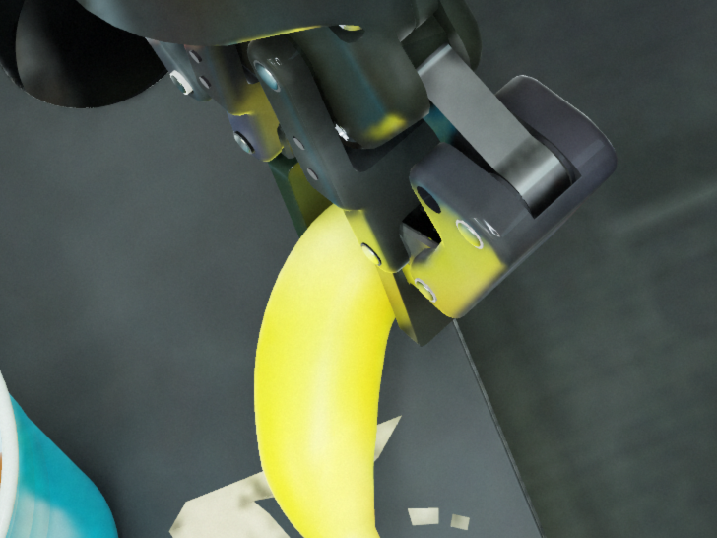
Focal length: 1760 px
The spot at x=326, y=101 is how far from the camera? Answer in a sentence.
Answer:
It's 12.3 inches away.
Please determine whether the spot at x=338, y=471 is closer to the camera than the spot at x=466, y=503. Reply YES or NO.
Answer:
YES
Tell me the distance between the camera and the spot at x=51, y=106. Answer in a sentence.
Answer:
Its depth is about 20.6 inches.
What's the depth to the spot at x=11, y=336? Tell me briefly.
Answer:
19.9 inches or so.
What's the distance between the spot at x=51, y=106 and the spot at x=202, y=349? Tell me briefly.
Answer:
roughly 3.6 inches
The spot at x=326, y=101 is how far from the spot at x=466, y=503? Answer in a sentence.
Answer:
That's roughly 7.0 inches.
Can you measure the spot at x=127, y=390 to the spot at x=338, y=471? Tell me briefly.
Answer:
~5.3 inches
How far from the camera would you say the spot at x=127, y=390 is? Answer in a sentence.
Answer:
It's 19.4 inches away.
